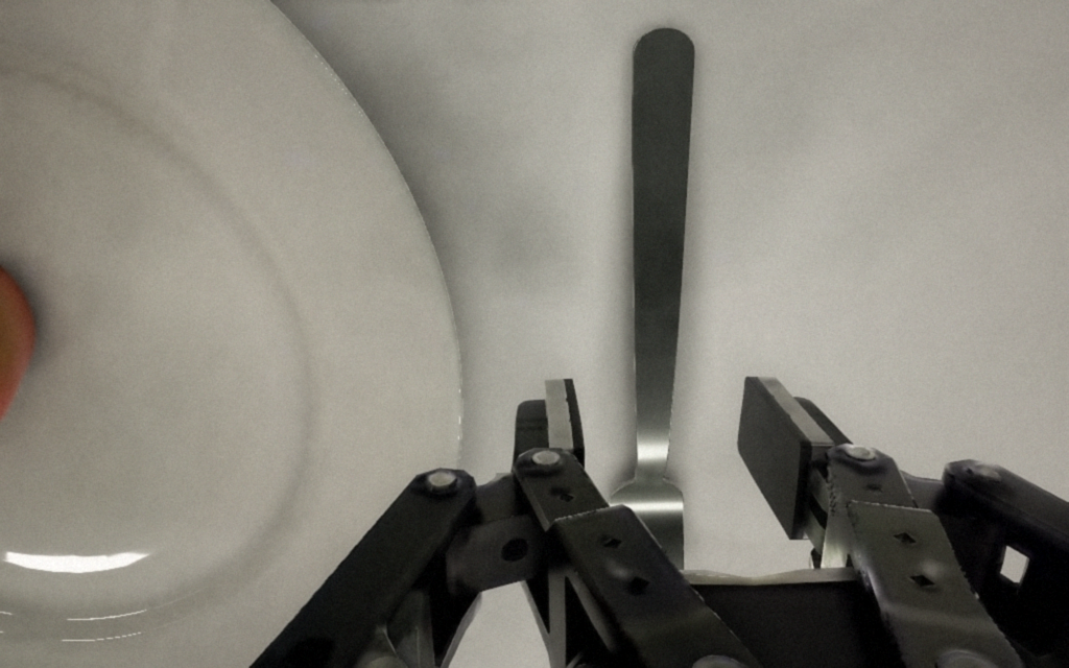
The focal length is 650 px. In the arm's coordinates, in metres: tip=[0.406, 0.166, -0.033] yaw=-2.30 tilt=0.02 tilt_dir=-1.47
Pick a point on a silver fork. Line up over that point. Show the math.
Silver fork: pixel (658, 191)
Where the gripper would land: (639, 374)
Gap right in the picture ≈ 0.005 m
Gap up in the picture ≈ 0.051 m
Picture right, in the arm's axes = (cos(yaw), sin(yaw)) = (cos(-2.30), sin(-2.30)) = (-0.666, -0.746)
Picture up, in the arm's axes = (-sin(yaw), cos(yaw)) = (0.746, -0.666)
Move = gap right × picture right + gap up × picture up = 0.005 × (-0.666, -0.746) + 0.051 × (0.746, -0.666) = (0.035, -0.038) m
Target = tip + move = (0.406, 0.166) + (0.035, -0.038) = (0.441, 0.128) m
Distance to move = √(0.035² + (-0.038)²) = 0.052 m
Lined up before moving (within 0.02 m)? 0.052 ≥ 0.02, so no
